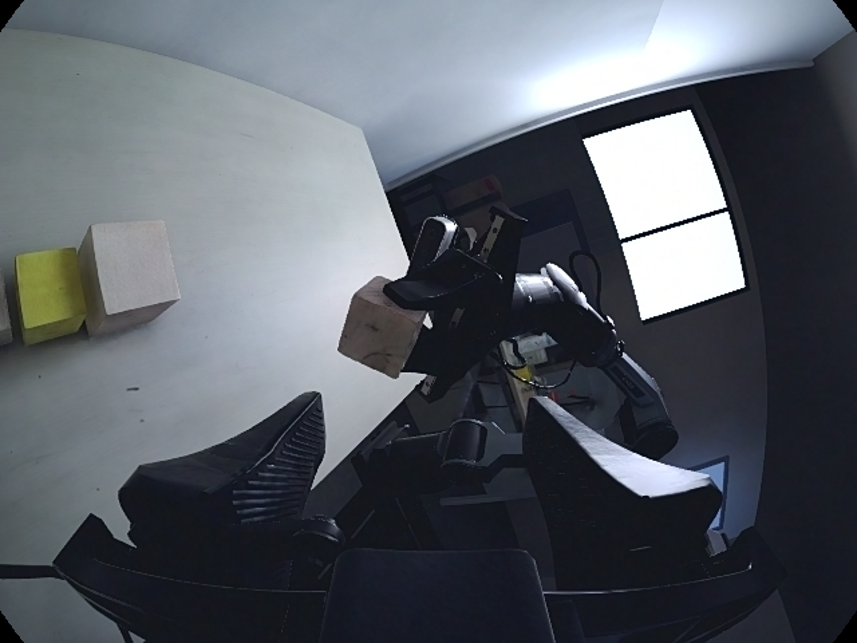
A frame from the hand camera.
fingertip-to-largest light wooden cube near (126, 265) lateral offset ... left by 0.25 m
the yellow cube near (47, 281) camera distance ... 0.16 m
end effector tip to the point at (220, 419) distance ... 0.34 m
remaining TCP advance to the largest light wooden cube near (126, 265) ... 0.12 m
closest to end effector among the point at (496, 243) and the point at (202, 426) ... the point at (496, 243)
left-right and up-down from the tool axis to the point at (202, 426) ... left by 0.25 m, down by 0.14 m
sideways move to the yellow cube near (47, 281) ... left by 0.30 m
